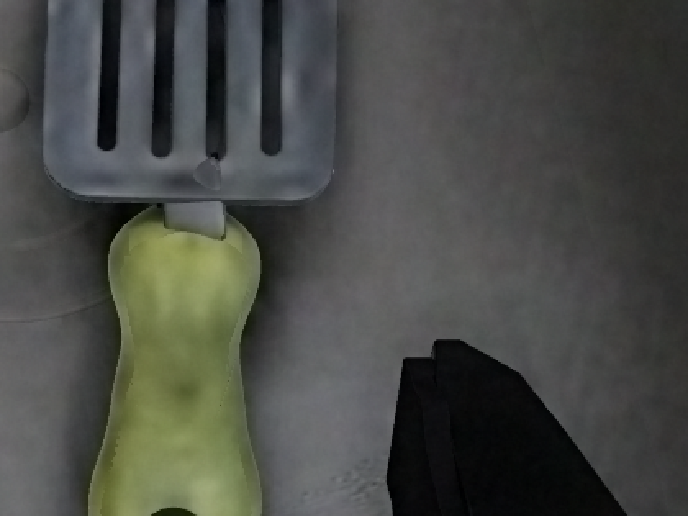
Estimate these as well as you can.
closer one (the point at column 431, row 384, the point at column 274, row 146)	The point at column 431, row 384.
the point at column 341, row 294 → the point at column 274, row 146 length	2.2 centimeters.
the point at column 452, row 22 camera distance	15.3 centimeters.
